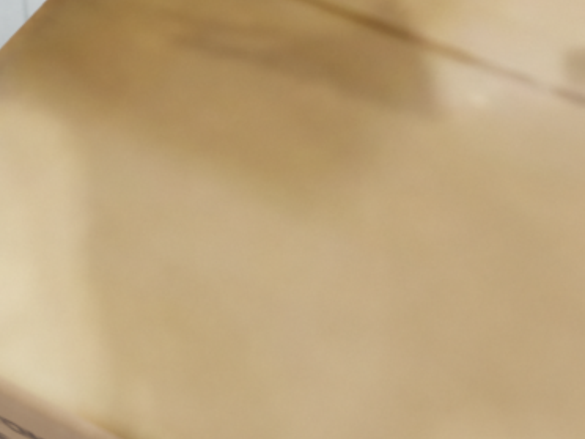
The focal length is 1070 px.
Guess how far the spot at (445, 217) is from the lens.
321 mm

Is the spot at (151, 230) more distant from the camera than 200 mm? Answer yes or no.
yes

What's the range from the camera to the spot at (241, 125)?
340 mm

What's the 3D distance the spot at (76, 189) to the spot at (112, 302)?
41 mm

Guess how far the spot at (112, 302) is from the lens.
306 mm

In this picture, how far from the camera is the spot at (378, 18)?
366 mm

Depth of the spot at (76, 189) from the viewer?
327 mm

